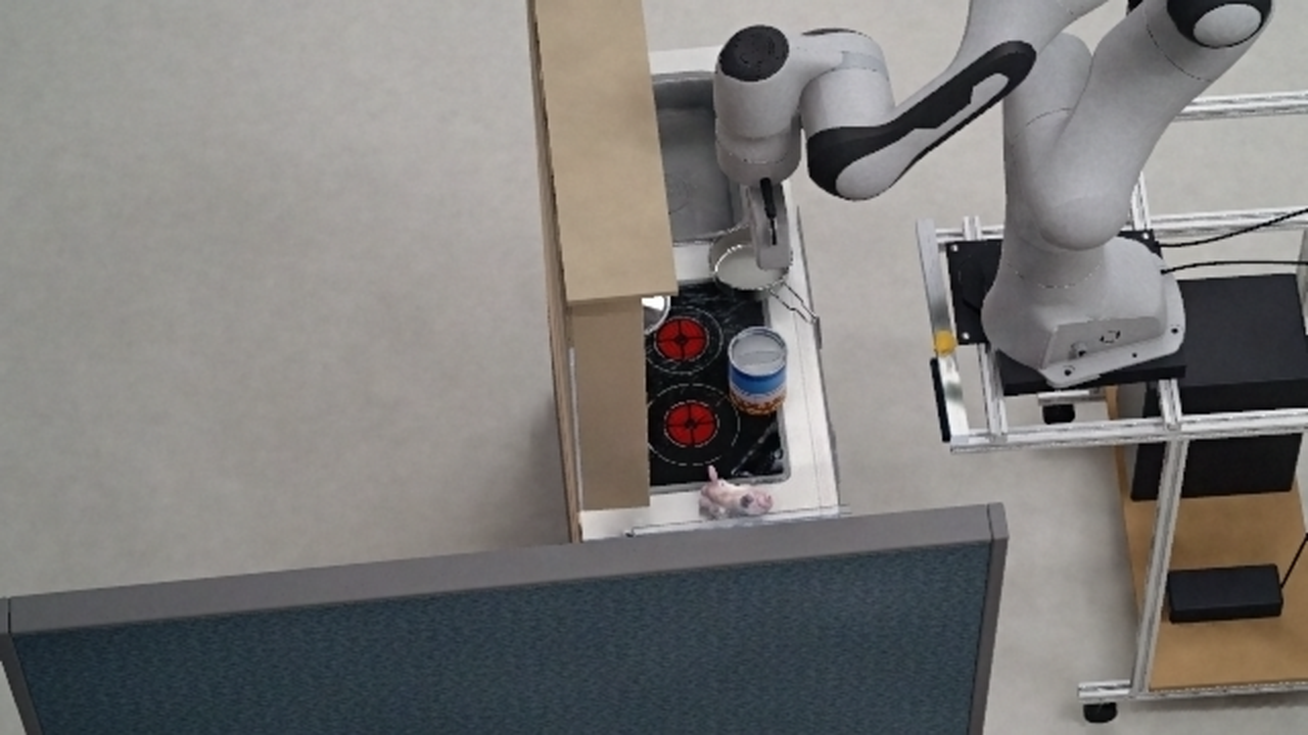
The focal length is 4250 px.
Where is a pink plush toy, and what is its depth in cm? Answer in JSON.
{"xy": [738, 501], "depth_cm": 461.8}
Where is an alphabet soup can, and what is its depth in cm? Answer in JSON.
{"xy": [749, 360], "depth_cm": 466.5}
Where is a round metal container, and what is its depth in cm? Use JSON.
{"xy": [728, 256], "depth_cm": 482.8}
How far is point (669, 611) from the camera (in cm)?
438.8
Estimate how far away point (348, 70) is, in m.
5.848
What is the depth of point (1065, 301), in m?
4.611
